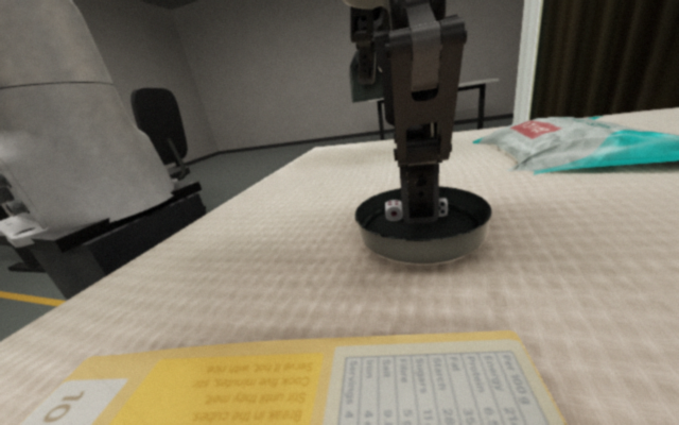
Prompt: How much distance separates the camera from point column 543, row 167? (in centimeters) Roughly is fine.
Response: 24 centimeters

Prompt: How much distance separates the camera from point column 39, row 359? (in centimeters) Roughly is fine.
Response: 12 centimeters

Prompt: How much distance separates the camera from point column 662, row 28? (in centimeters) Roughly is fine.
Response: 51 centimeters

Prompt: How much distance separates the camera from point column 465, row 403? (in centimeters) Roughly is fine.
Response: 6 centimeters

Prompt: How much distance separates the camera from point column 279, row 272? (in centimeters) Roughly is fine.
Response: 16 centimeters

